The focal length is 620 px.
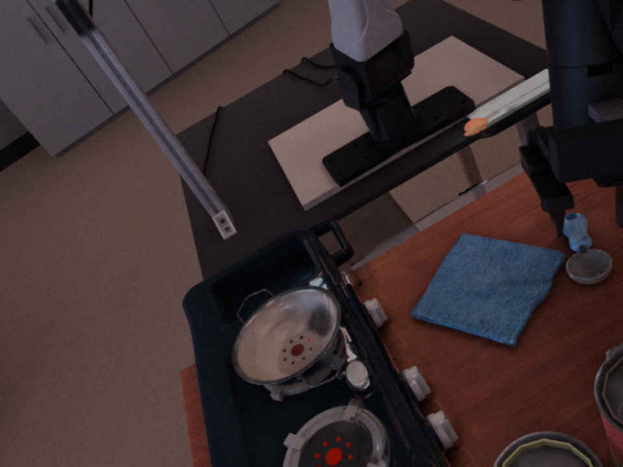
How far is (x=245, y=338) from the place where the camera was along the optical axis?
53.9 centimetres

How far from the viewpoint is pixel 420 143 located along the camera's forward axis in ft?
2.526

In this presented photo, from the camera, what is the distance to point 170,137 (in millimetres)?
746

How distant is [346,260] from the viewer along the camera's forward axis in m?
0.614

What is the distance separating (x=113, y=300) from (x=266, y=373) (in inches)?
70.93

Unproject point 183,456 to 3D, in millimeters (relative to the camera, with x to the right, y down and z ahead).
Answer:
(-311, 546, 1544)

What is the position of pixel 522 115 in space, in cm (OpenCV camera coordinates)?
(25.1, -14.1, 72.9)

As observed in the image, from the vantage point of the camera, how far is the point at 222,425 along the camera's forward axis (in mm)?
512

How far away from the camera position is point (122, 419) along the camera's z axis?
1.737 m

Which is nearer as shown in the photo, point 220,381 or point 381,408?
point 381,408

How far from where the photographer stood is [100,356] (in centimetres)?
199.6

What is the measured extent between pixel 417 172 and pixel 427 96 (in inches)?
5.55

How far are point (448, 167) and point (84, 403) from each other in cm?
129.6

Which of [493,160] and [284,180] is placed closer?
[284,180]

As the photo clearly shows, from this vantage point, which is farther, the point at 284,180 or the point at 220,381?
the point at 284,180

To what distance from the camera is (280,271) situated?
67.3 cm

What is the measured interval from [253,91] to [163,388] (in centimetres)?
98.1
